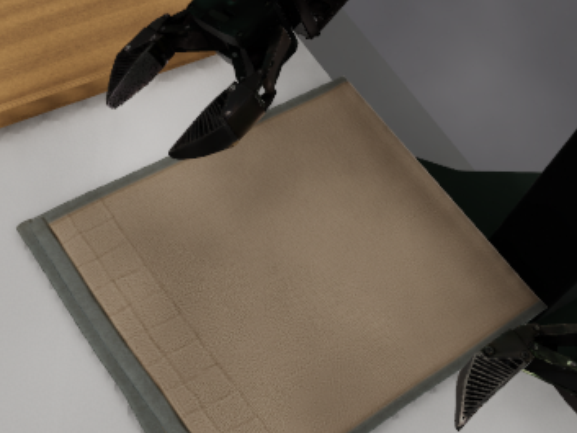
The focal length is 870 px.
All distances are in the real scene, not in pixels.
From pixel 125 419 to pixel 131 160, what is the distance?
267mm

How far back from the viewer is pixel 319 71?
38.46 inches

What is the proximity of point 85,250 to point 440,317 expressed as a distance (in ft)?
1.121

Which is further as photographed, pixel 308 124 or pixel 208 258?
pixel 308 124

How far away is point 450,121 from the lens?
2.029 metres

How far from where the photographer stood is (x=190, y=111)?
0.910 metres

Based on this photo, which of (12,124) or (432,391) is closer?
(432,391)

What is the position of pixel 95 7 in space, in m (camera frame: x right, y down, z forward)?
(-0.212, -0.229, 0.949)

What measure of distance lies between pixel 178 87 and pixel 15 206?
0.223 m

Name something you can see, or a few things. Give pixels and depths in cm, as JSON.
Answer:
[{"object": "beige towel", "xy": [314, 281], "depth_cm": 82.6}]

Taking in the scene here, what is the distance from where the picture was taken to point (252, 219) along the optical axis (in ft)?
2.785

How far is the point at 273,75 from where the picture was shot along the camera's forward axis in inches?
27.04

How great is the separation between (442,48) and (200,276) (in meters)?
1.496

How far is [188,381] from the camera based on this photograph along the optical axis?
2.449 feet

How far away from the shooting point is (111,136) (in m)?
0.873

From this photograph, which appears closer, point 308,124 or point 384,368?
point 384,368

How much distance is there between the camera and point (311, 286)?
82.2 centimetres

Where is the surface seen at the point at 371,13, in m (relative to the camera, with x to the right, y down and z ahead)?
(0.205, -0.501, 2.162)
